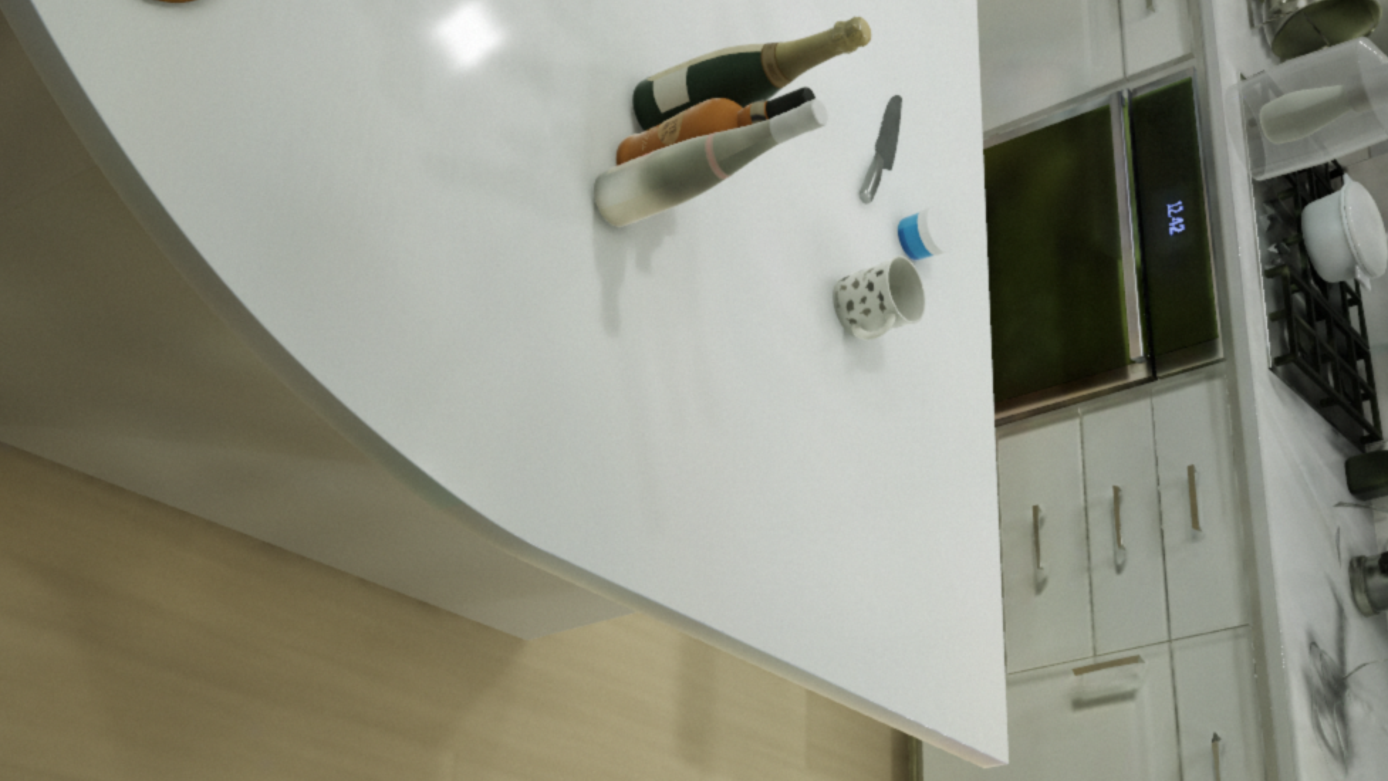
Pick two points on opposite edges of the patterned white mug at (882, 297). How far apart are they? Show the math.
Actual size ≈ 13.1 cm
Edge pixels: (836, 315), (921, 283)
Apparent size = √((921 - 836)² + (315 - 283)²) = 91 px
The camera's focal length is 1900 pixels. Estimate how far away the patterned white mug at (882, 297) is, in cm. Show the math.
Depth = focal length × actual size / apparent size = 1900 × 13.1 / 91 = 273.5 cm
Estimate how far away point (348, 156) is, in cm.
189.5
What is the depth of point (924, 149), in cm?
293.5
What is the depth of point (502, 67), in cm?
213.2
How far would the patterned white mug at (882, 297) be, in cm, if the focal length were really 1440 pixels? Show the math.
Depth = focal length × actual size / apparent size = 1440 × 13.1 / 91 = 207.3 cm
